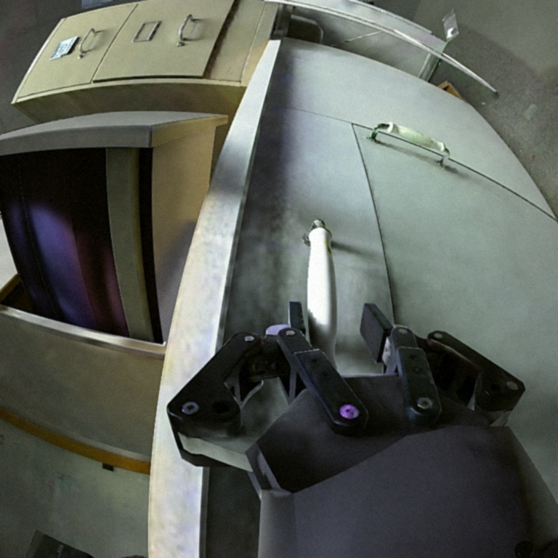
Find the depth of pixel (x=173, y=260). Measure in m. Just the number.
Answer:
0.343
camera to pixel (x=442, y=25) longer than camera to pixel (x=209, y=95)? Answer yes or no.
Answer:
yes
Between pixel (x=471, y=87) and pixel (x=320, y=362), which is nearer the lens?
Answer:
pixel (x=320, y=362)
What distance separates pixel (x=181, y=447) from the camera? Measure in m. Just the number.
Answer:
0.079
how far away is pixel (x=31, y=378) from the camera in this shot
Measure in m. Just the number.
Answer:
0.353
